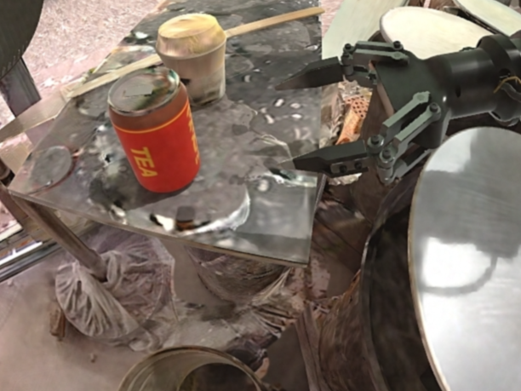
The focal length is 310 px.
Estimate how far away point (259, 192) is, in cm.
28.3
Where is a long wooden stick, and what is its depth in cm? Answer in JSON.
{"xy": [285, 19], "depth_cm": 49.6}
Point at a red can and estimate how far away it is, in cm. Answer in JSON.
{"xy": [153, 151], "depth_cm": 23.8}
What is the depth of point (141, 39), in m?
0.494
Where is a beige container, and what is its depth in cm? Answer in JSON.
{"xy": [203, 37], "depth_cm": 29.1}
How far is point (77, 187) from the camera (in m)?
0.302
